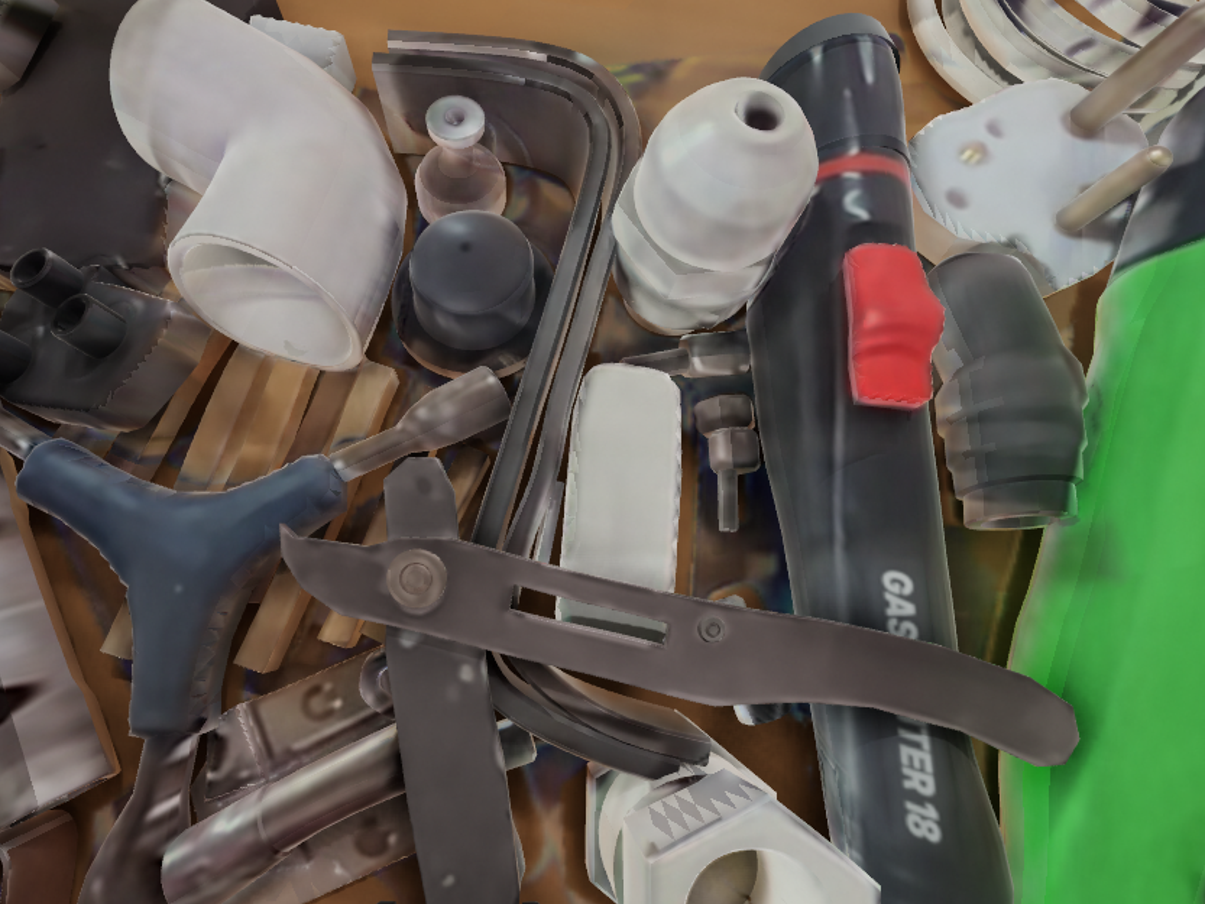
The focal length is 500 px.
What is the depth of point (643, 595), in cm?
7.9
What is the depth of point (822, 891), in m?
0.062
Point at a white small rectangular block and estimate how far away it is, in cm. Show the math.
Position in the image: (635, 473)
Edge pixels: (567, 471), (681, 480)
Span in pixels = √((681 − 567)² + (480 − 471)²) = 114 px
Real span ≈ 2.1 cm
Distance = focal length × real span ÷ span in pixels = 500 × 2.1 ÷ 114 = 9.2 cm
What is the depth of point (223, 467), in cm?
10.7
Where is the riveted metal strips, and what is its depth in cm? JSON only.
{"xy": [430, 634], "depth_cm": 7.9}
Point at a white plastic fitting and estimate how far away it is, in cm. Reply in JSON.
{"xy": [741, 203], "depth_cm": 7.8}
